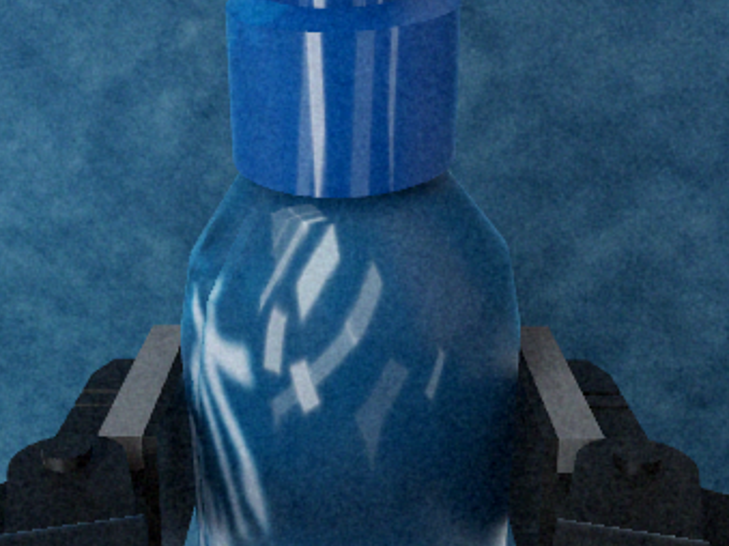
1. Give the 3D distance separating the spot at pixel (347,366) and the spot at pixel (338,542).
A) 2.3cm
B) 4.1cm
A)
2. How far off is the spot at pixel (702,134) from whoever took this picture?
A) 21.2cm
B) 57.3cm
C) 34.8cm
A)
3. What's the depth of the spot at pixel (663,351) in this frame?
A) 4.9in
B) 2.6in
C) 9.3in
C)
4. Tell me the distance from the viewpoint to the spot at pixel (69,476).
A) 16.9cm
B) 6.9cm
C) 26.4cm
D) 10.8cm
D)
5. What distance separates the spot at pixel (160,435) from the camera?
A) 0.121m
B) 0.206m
A)
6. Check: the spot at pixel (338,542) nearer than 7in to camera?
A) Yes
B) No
A)
